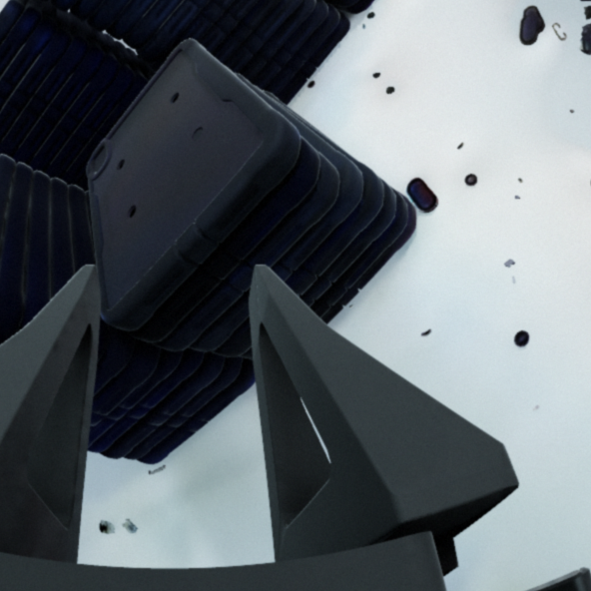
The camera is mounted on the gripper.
The cases at pixel (255, 11) appears at a camera distance of 33.2 cm.
The range from the camera to the dark rectangular container at pixel (225, 149) is 21.8 cm.
With the spot at (6, 200) set to zero depth, the spot at (105, 84) sits at 6.9 cm.
The distance of the spot at (23, 2) from the dark rectangular container at pixel (225, 149) is about 27.0 cm.
